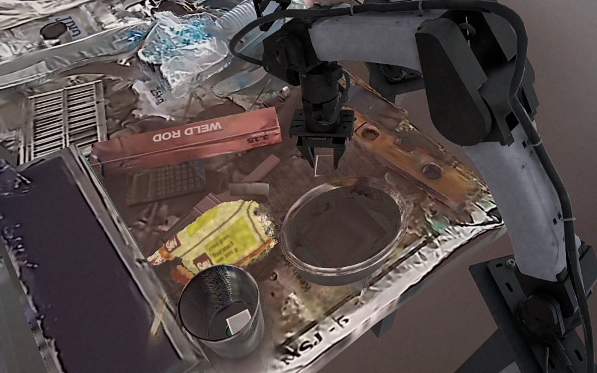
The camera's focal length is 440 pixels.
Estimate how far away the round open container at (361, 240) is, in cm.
70.3
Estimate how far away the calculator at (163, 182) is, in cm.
80.0
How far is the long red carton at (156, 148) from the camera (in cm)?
82.6
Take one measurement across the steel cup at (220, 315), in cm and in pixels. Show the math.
Real size ~ 10.4 cm
Edges: (202, 342), (250, 274)
Size in the image = sqrt((250 - 202)**2 + (342 - 274)**2) = 83 px
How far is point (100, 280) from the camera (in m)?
0.643
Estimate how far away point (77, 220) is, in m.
0.707
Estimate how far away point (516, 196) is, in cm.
47.3
